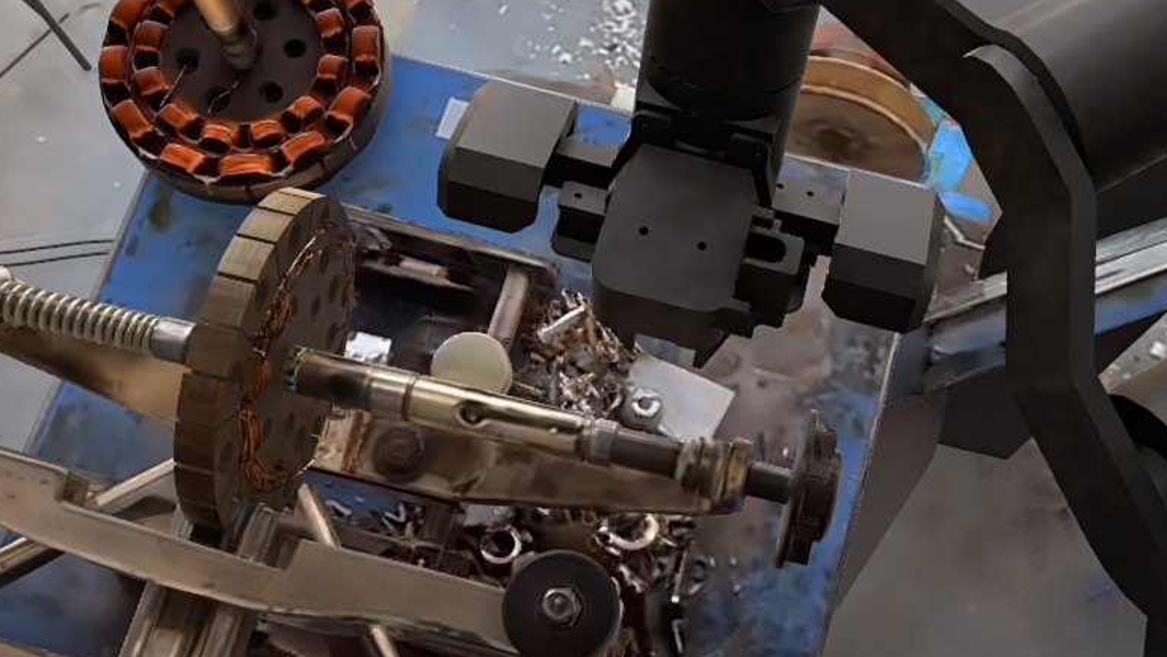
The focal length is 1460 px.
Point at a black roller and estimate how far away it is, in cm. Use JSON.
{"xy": [604, 601], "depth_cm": 43.1}
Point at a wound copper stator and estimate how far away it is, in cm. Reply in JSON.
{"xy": [257, 76], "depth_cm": 67.4}
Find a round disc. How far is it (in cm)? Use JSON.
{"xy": [233, 423], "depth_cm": 46.4}
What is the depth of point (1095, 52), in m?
0.281
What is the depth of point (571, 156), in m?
0.548
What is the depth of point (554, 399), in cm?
66.1
